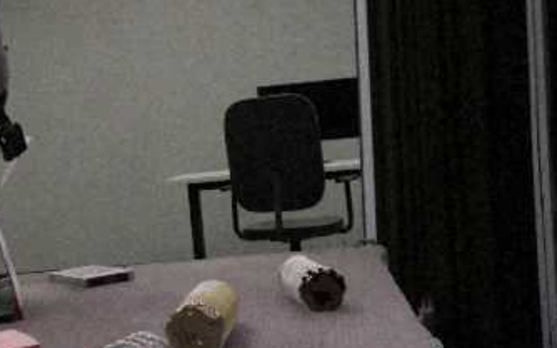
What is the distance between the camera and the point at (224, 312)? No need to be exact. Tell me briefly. 1.02 metres from the camera.
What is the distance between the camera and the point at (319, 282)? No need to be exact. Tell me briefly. 1.20 metres from the camera.
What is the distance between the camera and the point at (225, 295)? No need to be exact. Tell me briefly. 1.08 metres from the camera.
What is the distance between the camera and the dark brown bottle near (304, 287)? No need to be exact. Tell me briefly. 1.19 metres from the camera.
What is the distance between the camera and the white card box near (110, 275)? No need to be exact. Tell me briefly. 1.62 metres from the camera.
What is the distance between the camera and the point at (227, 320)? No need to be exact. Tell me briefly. 1.02 metres from the camera.
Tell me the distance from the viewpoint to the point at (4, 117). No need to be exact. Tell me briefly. 1.27 metres.
